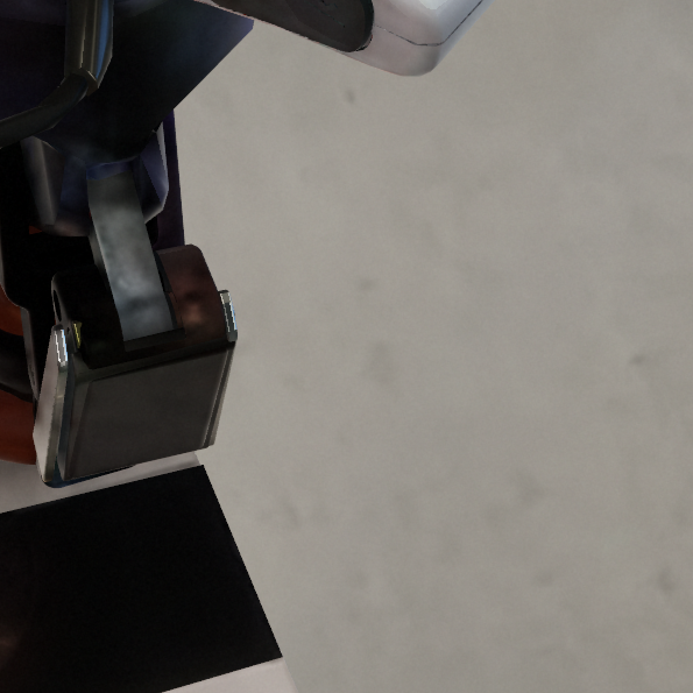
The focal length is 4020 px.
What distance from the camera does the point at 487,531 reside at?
5.827ft

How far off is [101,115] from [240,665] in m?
0.154

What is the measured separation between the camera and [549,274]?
185.2 centimetres

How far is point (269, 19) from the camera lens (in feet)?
2.099

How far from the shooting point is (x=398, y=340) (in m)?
1.827

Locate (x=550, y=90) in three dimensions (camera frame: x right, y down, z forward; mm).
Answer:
(97, -122, 1908)

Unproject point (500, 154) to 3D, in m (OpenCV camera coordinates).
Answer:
(0.072, -0.090, 1.886)

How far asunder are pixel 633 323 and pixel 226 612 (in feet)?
3.417

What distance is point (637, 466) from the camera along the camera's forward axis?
5.903 feet

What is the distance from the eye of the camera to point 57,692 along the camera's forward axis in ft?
2.625

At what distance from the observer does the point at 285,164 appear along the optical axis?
187.5cm

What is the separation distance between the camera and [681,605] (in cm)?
176.3

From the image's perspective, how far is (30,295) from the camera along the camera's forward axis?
74.7 centimetres

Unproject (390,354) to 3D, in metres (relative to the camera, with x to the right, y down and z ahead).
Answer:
(0.020, 0.004, 1.823)

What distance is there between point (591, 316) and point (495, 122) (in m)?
0.115
